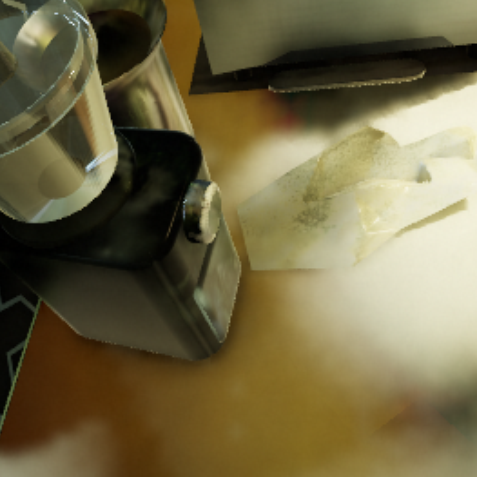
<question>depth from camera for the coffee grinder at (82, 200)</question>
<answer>13.3 in</answer>
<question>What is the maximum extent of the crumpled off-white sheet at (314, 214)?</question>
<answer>8.9 in</answer>
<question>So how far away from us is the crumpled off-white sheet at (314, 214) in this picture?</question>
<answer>19.5 in</answer>
